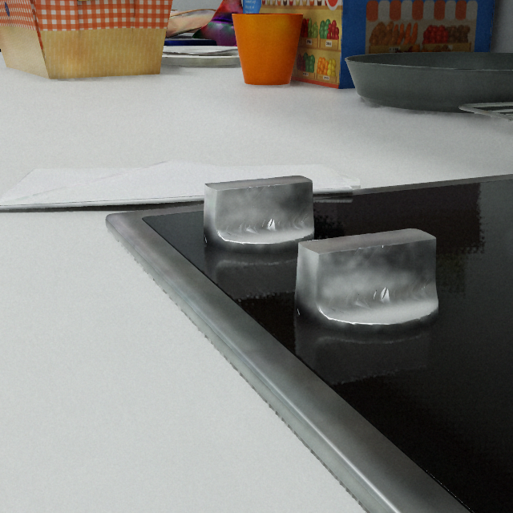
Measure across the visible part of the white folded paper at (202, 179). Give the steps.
Actual size ≈ 16.7 cm
Opposite edges: (9, 189), (339, 172)
Size in pixels = √((339 - 9)² + (189 - 172)²) = 330 px
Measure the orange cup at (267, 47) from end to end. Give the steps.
Actual size ≈ 7.7 cm
Opposite edges: (267, 13), (267, 84)
Size in pixels = 84 - 13 = 71 px
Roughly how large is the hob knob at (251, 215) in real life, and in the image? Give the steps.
Actual size ≈ 4.1 cm
Opposite edges: (203, 217), (313, 213)
Size in pixels = √((313 - 203)² + (217 - 213)²) = 110 px
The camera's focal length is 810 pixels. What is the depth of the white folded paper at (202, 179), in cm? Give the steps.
Distance from the camera = focal length · actual size / size in pixels = 810 · 16.7 / 330 = 41.0 cm
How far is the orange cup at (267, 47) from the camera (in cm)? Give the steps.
Distance from the camera = focal length · actual size / size in pixels = 810 · 7.7 / 71 = 87.8 cm
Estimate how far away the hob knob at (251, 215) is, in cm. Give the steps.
Distance from the camera = focal length · actual size / size in pixels = 810 · 4.1 / 110 = 30.2 cm
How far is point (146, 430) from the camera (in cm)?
17.9
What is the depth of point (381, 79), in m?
0.701
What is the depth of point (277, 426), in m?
0.181
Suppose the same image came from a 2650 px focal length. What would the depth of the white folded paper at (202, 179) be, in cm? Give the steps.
Distance from the camera = focal length · actual size / size in pixels = 2650 · 16.7 / 330 = 134.1 cm
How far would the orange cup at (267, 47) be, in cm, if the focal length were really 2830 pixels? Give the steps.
Distance from the camera = focal length · actual size / size in pixels = 2830 · 7.7 / 71 = 306.9 cm
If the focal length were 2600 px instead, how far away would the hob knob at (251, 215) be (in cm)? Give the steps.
Distance from the camera = focal length · actual size / size in pixels = 2600 · 4.1 / 110 = 96.9 cm
